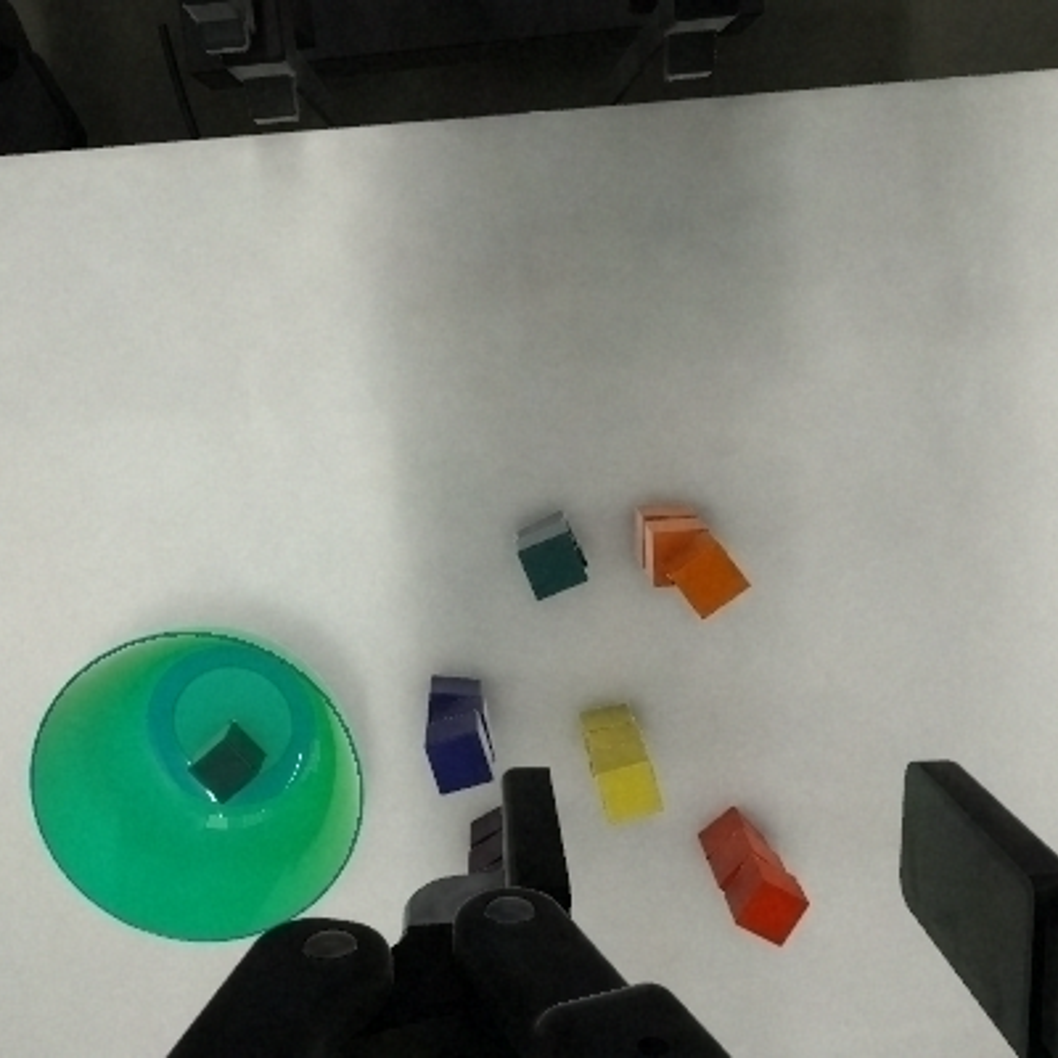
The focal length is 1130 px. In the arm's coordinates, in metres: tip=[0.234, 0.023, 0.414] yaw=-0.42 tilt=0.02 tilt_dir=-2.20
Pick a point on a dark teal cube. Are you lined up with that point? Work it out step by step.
Dark teal cube: pixel (556, 551)
Going straight down, the gripper lands at: (547, 436)
Offset right in the picture ≈ 0.001 m
Offset up in the picture ≈ -0.046 m
Picture right, in the arm's axes = (cos(yaw), sin(yaw)) = (cos(-0.42), sin(-0.42)) = (0.913, -0.408)
Picture up, in the arm's axes = (-sin(yaw), cos(yaw)) = (0.408, 0.913)
Move = offset right · picture right + offset up · picture up = 0.001 · (0.913, -0.408) + (-0.046) · (0.408, 0.913) = (-0.018, -0.042) m
Target = tip + move = (0.234, 0.023) + (-0.018, -0.042) = (0.216, -0.019) m
Distance to move = √((-0.018)² + (-0.042)²) = 0.046 m
Lined up (within 0.02 m)? 0.046 ≥ 0.02, so no
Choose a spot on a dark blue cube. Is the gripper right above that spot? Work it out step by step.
Dark blue cube: pixel (453, 760)
Going straight down, the gripper lands at: (547, 436)
Offset right in the picture ≈ -0.048 m
Offset up in the picture ≈ -0.134 m
Picture right, in the arm's axes = (cos(yaw), sin(yaw)) = (cos(-0.42), sin(-0.42)) = (0.913, -0.408)
Picture up, in the arm's axes = (-sin(yaw), cos(yaw)) = (0.408, 0.913)
Move = offset right · picture right + offset up · picture up = -0.048 · (0.913, -0.408) + (-0.134) · (0.408, 0.913) = (-0.098, -0.103) m
Target = tip + move = (0.234, 0.023) + (-0.098, -0.103) = (0.136, -0.080) m
Distance to move = √((-0.098)² + (-0.103)²) = 0.142 m
Lined up (within 0.02 m)? 0.142 ≥ 0.02, so no
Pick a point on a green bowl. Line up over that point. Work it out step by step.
Green bowl: pixel (297, 839)
Going straight down, the gripper lands at: (547, 436)
Offset right in the picture ≈ -0.129 m
Offset up in the picture ≈ -0.196 m
Picture right, in the arm's axes = (cos(yaw), sin(yaw)) = (cos(-0.42), sin(-0.42)) = (0.913, -0.408)
Picture up, in the arm's axes = (-sin(yaw), cos(yaw)) = (0.408, 0.913)
Move = offset right · picture right + offset up · picture up = -0.129 · (0.913, -0.408) + (-0.196) · (0.408, 0.913) = (-0.198, -0.126) m
Target = tip + move = (0.234, 0.023) + (-0.198, -0.126) = (0.036, -0.103) m
Distance to move = √((-0.198)² + (-0.126)²) = 0.235 m
Lined up to begin with (within 0.02 m)? 0.235 ≥ 0.02, so no
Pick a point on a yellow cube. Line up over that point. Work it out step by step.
Yellow cube: pixel (636, 778)
Going straight down, the gripper lands at: (547, 436)
Offset right in the picture ≈ 0.033 m
Offset up in the picture ≈ -0.146 m
Picture right, in the arm's axes = (cos(yaw), sin(yaw)) = (cos(-0.42), sin(-0.42)) = (0.913, -0.408)
Picture up, in the arm's axes = (-sin(yaw), cos(yaw)) = (0.408, 0.913)
Move = offset right · picture right + offset up · picture up = 0.033 · (0.913, -0.408) + (-0.146) · (0.408, 0.913) = (-0.029, -0.147) m
Target = tip + move = (0.234, 0.023) + (-0.029, -0.147) = (0.205, -0.124) m
Distance to move = √((-0.029)² + (-0.147)²) = 0.150 m
Lined up to begin with (within 0.02 m)? 0.150 ≥ 0.02, so no
